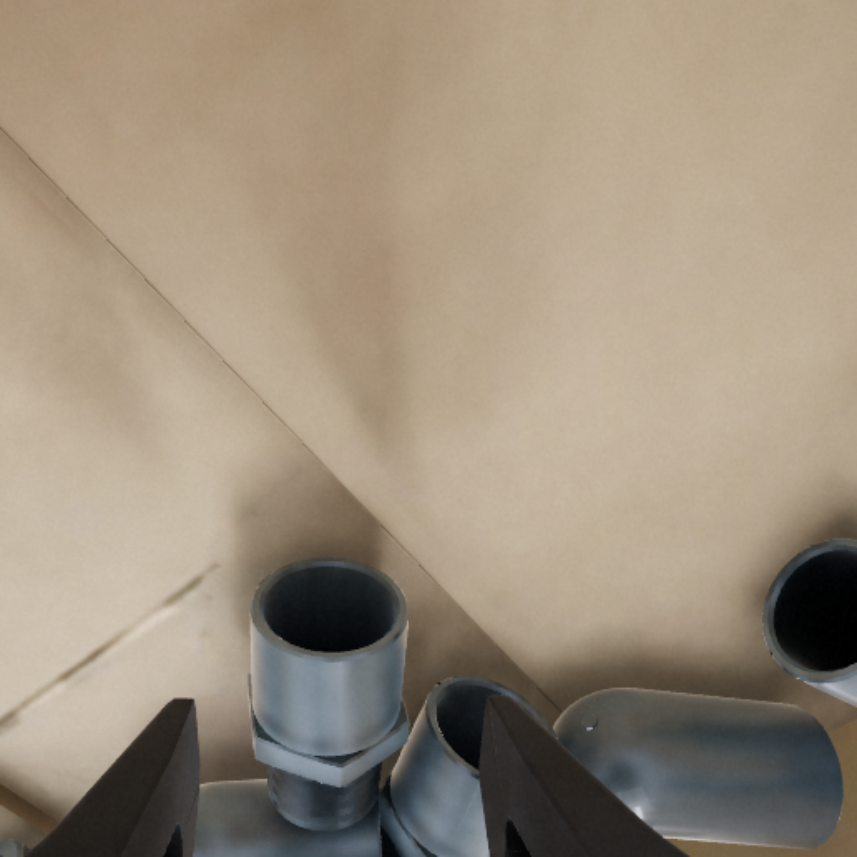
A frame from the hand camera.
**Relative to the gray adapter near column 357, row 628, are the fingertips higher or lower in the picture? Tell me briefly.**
The fingertips are lower in the picture.

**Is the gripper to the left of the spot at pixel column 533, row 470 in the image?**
yep

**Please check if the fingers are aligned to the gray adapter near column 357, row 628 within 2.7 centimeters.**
yep

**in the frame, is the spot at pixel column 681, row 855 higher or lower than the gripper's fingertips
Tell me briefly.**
The spot at pixel column 681, row 855 is lower in the frame.

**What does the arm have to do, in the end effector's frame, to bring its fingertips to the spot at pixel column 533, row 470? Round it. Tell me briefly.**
You'd move 3 centimeters right, 2 centimeters up and 4 centimeters forward.

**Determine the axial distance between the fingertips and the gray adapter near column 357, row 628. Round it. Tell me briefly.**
4 centimeters or so.

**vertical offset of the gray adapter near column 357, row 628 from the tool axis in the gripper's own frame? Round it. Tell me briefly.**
You'd move 1 centimeter down.

